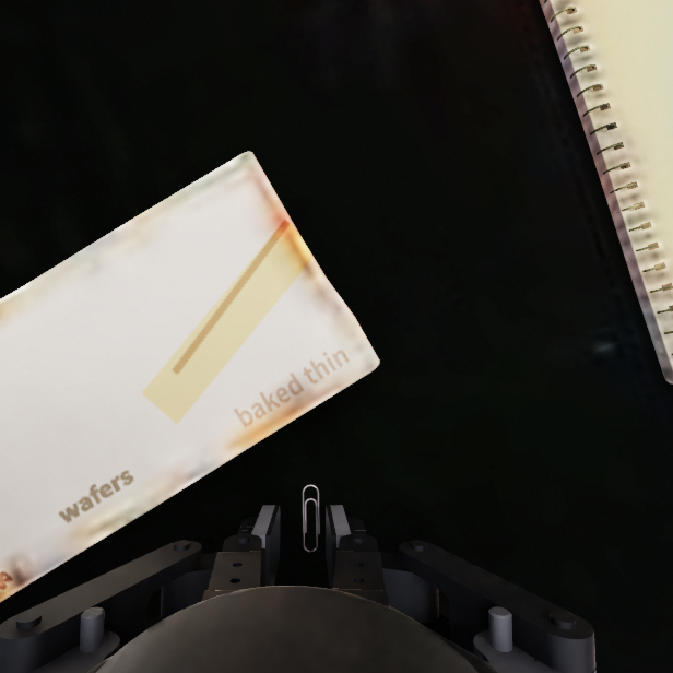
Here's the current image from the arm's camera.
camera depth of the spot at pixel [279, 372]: 16 centimeters
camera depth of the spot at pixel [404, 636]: 6 centimeters
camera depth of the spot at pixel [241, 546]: 15 centimeters
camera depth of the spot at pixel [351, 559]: 13 centimeters
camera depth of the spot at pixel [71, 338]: 16 centimeters
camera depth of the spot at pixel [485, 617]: 12 centimeters
